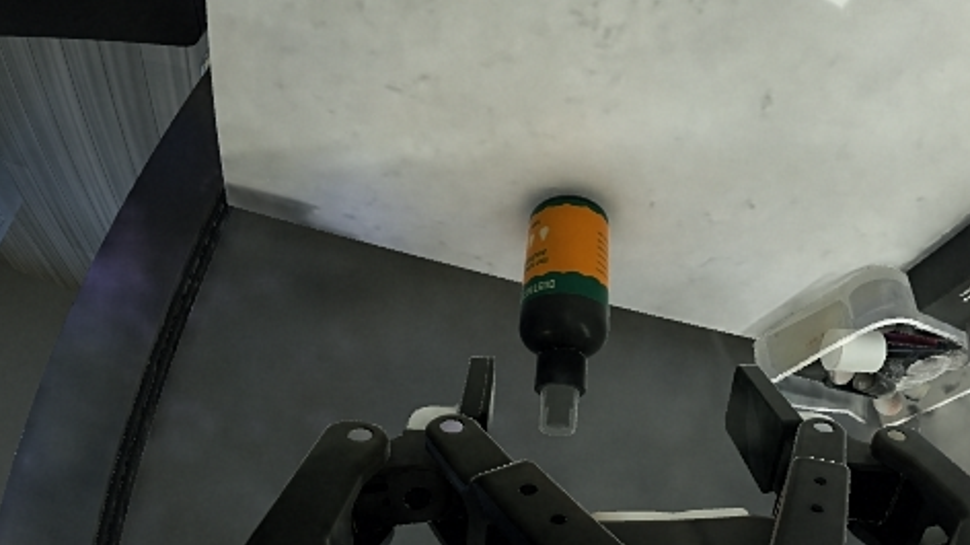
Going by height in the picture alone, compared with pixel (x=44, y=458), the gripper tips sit higher.
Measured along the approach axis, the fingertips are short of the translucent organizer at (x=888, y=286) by 15.5 centimeters.
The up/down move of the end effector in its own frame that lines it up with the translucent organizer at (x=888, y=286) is 2.1 centimeters down.
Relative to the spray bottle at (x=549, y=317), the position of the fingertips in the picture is lower.
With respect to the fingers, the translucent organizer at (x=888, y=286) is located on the right.
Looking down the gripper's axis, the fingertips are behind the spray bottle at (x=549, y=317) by 9.4 centimeters.
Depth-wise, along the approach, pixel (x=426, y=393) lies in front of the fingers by 16.2 centimeters.
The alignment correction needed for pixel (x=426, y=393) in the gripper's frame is 8.7 centimeters to the left and 9.0 centimeters down.
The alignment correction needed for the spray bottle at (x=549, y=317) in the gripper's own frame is 1.4 centimeters to the left and 1.3 centimeters down.
